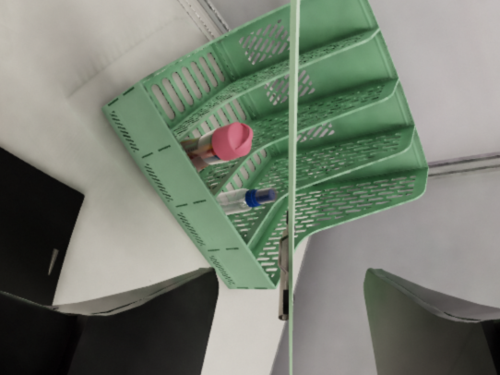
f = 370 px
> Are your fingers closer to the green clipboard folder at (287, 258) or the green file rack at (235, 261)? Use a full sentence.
When the green clipboard folder at (287, 258) and the green file rack at (235, 261) are compared by distance to the fingertips, the closer is the green clipboard folder.
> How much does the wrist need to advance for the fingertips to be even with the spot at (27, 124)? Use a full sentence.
The remaining forward travel before the fingers are even with the spot at (27, 124) is 8.5 inches.
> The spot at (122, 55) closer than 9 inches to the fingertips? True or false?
False.
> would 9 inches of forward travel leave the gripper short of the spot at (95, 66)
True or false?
True.
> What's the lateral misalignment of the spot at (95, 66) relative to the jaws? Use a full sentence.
The lateral move that lines the hand up with the spot at (95, 66) is 10.3 inches left.
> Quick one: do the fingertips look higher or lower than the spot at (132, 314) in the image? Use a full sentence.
In the image, the fingertips appear higher than the spot at (132, 314).
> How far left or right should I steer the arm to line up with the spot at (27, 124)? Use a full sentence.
To be in line with the spot at (27, 124), the fingertips should slide 11.6 inches left.
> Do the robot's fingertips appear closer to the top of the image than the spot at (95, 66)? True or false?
False.
